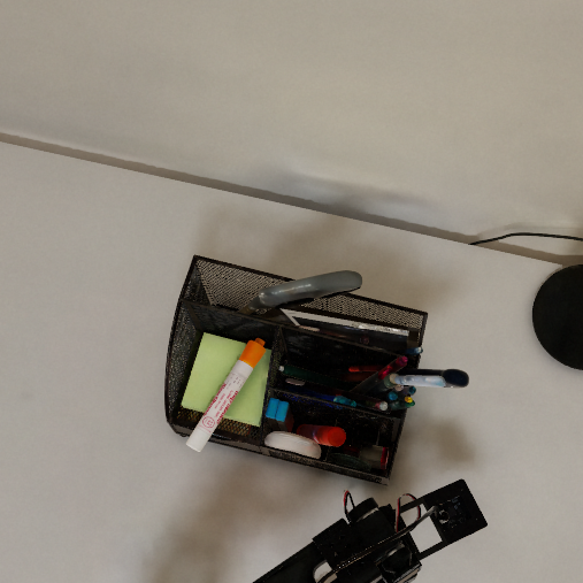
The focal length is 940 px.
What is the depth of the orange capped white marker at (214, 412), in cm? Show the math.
True size ≈ 9.2 cm
Endpoints: (192, 448), (246, 363)
Size in the image = sqrt((246 - 192)^2 + (448 - 363)^2) = 101 px
Distance from the camera = focal length * true size / size in the image = 940 * 9.2 / 101 = 85.6 cm
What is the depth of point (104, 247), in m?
0.975
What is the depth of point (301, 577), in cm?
69.4
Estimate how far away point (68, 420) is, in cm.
92.9
